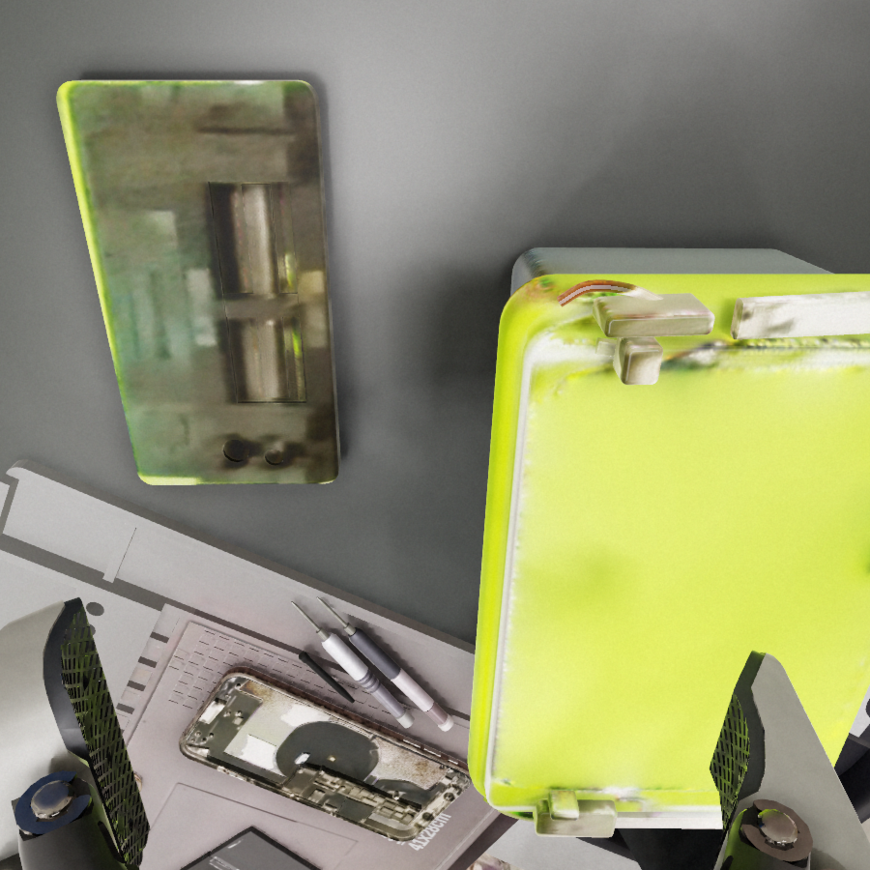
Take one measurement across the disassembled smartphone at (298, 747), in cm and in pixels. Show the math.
Real size ≈ 14.4 cm
Edge pixels: (201, 705), (445, 810)
Apparent size = sqrt((445 - 201)^2 + (810 - 705)^2) = 266 px
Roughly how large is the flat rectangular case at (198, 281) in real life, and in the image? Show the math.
Real size ≈ 13.9 cm
Edge pixels: (186, 80), (211, 484)
Apparent size = sqrt((211 - 186)^2 + (484 - 80)^2) = 405 px
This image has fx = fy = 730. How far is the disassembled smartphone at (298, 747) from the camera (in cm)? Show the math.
Depth = focal length * real size / apparent size = 730 * 14.4 / 266 = 39.5 cm
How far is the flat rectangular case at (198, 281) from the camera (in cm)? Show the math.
Depth = focal length * real size / apparent size = 730 * 13.9 / 405 = 25.1 cm
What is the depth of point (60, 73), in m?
0.230
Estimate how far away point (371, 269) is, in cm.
26.0
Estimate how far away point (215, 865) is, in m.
0.423
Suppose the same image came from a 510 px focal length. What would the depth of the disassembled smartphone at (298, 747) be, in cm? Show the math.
Depth = focal length * real size / apparent size = 510 * 14.4 / 266 = 27.6 cm
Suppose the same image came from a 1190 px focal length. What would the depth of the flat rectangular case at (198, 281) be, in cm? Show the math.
Depth = focal length * real size / apparent size = 1190 * 13.9 / 405 = 40.8 cm
